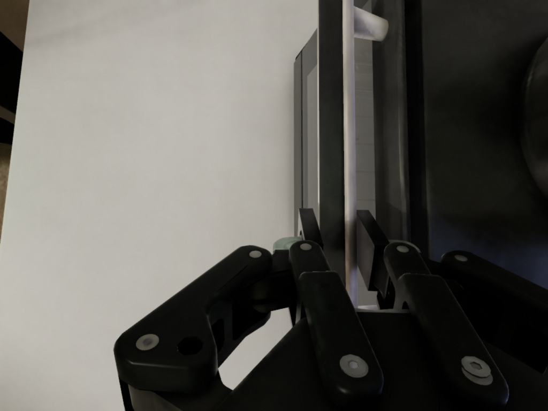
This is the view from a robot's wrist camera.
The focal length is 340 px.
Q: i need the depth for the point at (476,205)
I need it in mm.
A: Maybe 176 mm.
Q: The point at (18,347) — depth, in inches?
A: I'd estimate 12.5 in.
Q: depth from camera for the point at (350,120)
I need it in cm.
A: 16.2 cm.
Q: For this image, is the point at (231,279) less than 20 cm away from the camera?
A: yep
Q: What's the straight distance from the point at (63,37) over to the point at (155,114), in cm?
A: Straight line: 11.5 cm.
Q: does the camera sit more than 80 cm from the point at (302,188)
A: nope
